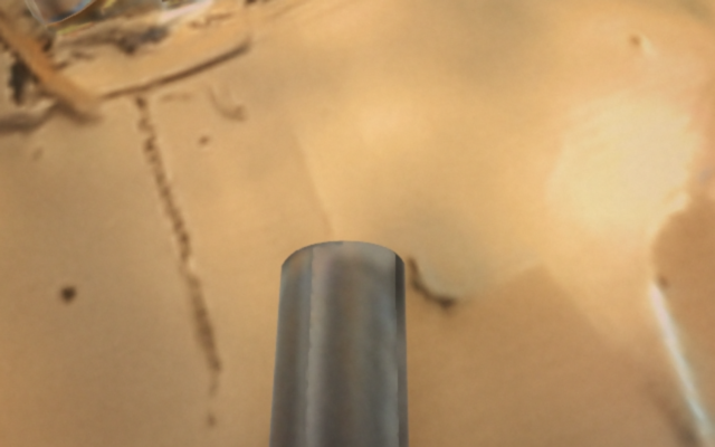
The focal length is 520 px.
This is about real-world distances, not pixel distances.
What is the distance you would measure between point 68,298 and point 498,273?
0.524ft

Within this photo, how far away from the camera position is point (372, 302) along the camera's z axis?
0.094 metres

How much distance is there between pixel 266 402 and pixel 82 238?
0.098 metres

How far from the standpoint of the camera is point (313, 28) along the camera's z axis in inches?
9.72

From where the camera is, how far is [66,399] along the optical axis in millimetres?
178

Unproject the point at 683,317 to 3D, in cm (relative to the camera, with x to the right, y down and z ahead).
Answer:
(11.5, 3.3, 18.4)

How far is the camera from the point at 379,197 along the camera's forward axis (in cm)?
20.8

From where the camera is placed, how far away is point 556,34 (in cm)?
24.1

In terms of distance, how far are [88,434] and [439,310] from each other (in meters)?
0.126

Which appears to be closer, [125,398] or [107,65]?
[125,398]

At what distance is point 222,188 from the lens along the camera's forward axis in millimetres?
212

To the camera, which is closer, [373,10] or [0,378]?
[0,378]

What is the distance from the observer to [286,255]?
0.651ft

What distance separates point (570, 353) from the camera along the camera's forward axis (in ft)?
0.591

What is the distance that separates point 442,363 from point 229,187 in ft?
0.354

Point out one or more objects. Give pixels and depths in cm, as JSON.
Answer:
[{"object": "dark grey metal tube", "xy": [333, 373], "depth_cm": 8.9}]

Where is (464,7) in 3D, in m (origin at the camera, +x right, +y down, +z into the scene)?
(0.051, -0.104, 0.250)

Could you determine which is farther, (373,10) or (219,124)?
(373,10)
